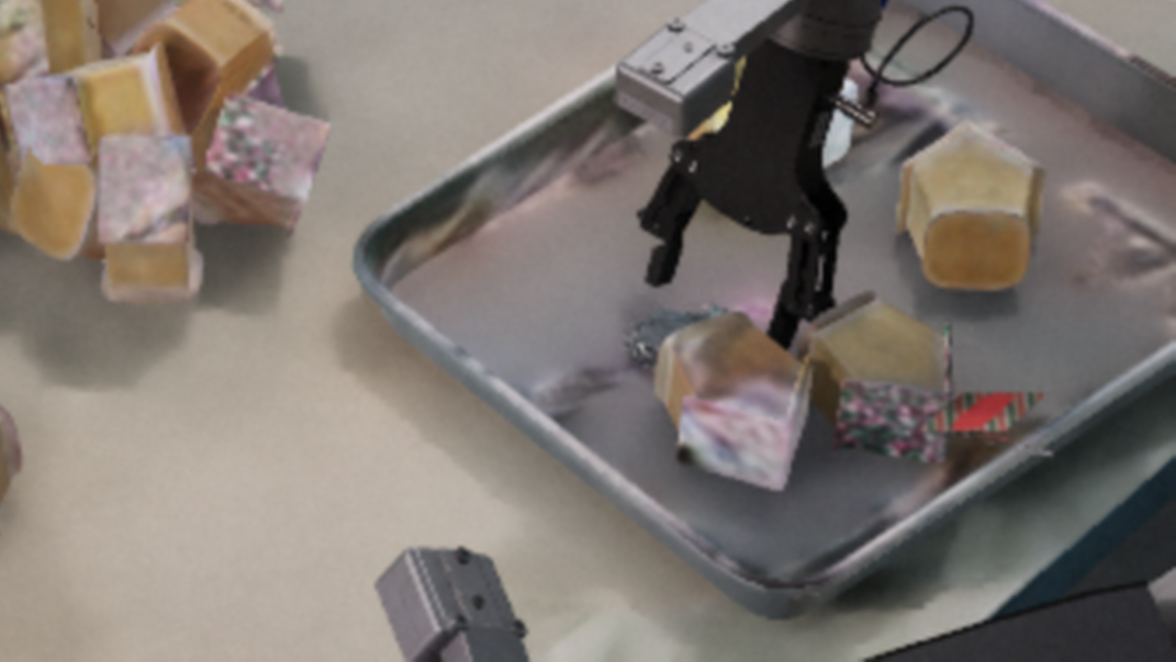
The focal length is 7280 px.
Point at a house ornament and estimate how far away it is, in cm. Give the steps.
Pixel: (869, 387)
Edge pixels: (805, 325), (964, 437)
Apparent span = √((964 − 805)² + (437 − 325)²) = 194 px
Real span ≈ 9.5 cm
Depth = focal length × real span / apparent span = 7280 × 9.5 / 194 = 356.5 cm
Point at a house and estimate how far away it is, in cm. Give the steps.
Pixel: (705, 369)
Edge pixels: (708, 472), (750, 318)
Apparent span = √((750 − 708)² + (472 − 318)²) = 160 px
Real span ≈ 7.9 cm
Depth = focal length × real span / apparent span = 7280 × 7.9 / 160 = 359.4 cm
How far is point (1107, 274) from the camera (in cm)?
360.5
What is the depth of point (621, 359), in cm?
354.5
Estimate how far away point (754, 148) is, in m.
3.508
